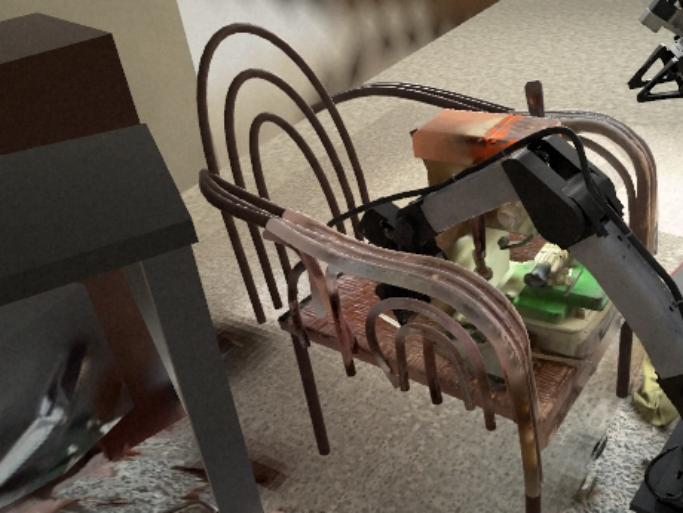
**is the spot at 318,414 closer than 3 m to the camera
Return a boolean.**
true

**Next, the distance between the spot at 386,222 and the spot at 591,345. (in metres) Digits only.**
0.38

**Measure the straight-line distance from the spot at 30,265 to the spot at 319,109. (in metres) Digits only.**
1.01

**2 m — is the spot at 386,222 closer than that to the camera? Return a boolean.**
true

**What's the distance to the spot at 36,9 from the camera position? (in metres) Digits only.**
2.19

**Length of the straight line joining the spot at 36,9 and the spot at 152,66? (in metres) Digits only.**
0.46

